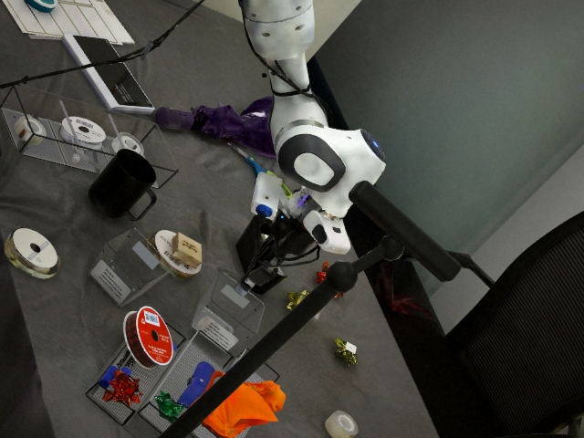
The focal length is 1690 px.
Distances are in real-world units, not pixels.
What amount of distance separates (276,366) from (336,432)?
15.9cm

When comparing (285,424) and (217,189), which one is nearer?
(285,424)

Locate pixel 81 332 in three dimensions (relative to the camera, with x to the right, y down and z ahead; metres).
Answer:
(-0.331, 0.179, 2.662)

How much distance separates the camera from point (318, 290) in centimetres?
216.8

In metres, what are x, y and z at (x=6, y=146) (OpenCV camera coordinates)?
(-0.488, -0.124, 2.891)

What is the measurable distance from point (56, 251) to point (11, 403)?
0.30 m

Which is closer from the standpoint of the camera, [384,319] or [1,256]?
[1,256]

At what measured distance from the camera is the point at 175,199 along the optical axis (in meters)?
3.13

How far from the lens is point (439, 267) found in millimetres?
2160

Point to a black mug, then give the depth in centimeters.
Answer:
(111,194), 289.8 centimeters

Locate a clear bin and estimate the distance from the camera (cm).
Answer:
(224, 322), 282.1 cm

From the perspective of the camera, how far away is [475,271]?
4012mm

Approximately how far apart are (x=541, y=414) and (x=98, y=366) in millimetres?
1514

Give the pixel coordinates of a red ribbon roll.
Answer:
[147,321]

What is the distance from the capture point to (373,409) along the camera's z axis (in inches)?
120.76

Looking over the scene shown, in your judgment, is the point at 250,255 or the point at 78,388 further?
the point at 250,255

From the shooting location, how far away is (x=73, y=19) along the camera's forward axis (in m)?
3.35

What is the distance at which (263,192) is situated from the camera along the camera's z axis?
2793mm

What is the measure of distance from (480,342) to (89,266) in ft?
4.81

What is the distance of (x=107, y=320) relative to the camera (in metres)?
2.73
